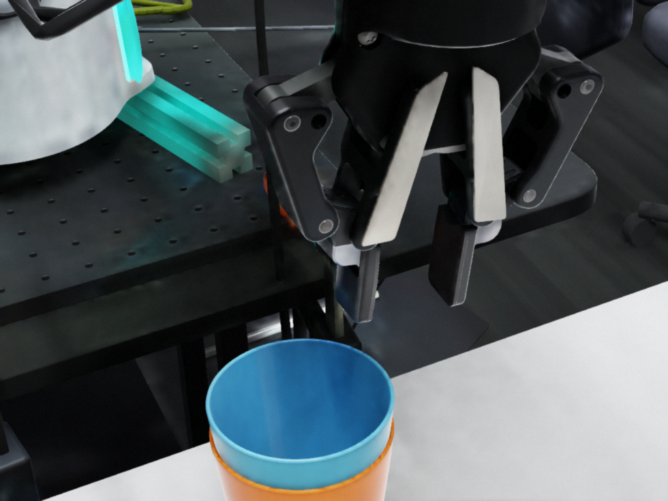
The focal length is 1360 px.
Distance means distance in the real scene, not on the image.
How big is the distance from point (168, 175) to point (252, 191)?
57mm

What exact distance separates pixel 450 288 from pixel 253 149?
1.158ft

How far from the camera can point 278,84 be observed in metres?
0.475

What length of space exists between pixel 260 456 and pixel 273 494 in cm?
1.9

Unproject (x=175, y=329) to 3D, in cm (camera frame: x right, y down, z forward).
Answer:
(-8.7, 4.3, 74.8)

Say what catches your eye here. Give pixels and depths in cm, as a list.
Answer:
- grey cable (218, 29): 99.2 cm
- yellow cable (171, 10): 102.7 cm
- blue cup (278, 400): 60.0 cm

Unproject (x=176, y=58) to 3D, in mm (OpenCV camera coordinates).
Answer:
(-114, -139, 982)

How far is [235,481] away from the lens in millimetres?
547

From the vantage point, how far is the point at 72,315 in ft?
2.480

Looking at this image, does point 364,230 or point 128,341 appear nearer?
point 364,230

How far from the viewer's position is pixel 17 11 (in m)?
0.492

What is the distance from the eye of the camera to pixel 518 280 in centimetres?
244.0

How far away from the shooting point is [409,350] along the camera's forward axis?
7.484ft

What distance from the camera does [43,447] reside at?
1.461 meters

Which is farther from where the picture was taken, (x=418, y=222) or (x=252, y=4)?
(x=252, y=4)

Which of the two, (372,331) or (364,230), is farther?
(372,331)

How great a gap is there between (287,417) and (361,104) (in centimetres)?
18.4

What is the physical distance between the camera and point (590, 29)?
6.614ft
